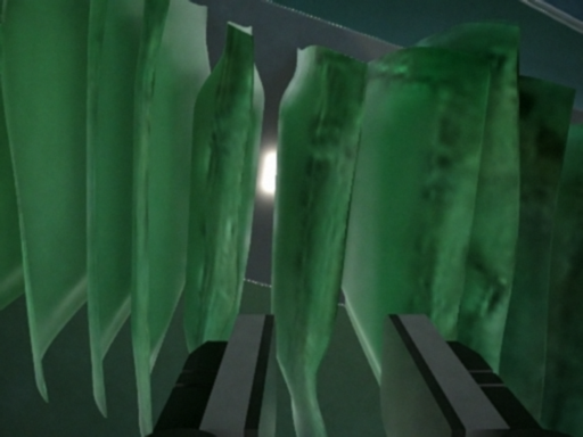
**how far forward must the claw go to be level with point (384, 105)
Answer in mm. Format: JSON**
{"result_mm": 27}

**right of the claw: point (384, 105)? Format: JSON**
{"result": true}

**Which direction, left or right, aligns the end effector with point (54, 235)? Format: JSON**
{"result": "left"}

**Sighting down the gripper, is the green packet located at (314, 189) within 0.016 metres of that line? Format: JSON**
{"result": false}

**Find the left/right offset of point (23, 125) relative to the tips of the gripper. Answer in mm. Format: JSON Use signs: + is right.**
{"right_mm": -52}

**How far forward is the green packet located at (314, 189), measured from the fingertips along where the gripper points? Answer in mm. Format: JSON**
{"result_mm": 9}

